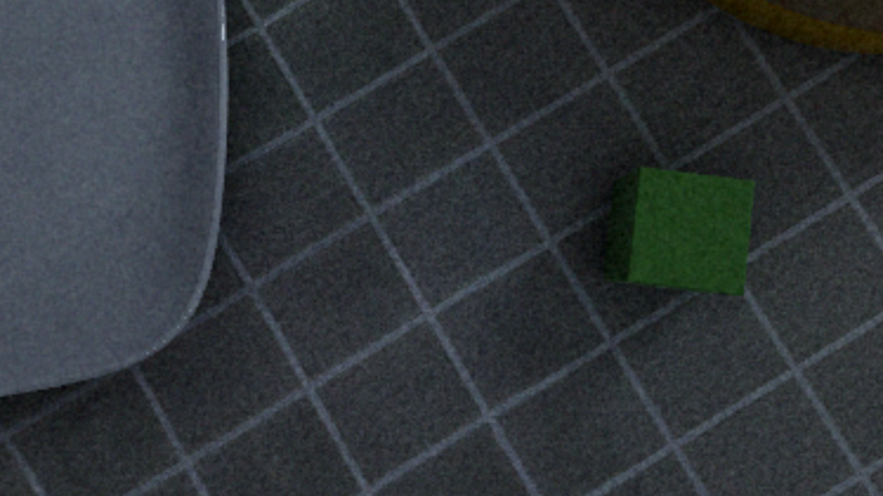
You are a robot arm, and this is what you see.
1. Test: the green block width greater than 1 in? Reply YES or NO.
YES
